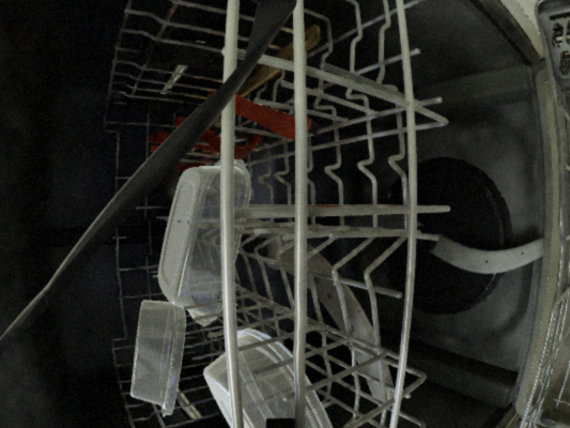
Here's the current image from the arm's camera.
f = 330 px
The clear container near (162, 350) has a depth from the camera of 14.5 inches.
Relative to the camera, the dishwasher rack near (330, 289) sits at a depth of 13.0 inches.
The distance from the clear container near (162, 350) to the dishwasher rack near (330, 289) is 8.9 inches.
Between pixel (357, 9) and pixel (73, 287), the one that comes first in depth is pixel (357, 9).
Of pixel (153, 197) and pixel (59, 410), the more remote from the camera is pixel (153, 197).
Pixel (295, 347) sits 4.8 inches from the camera.
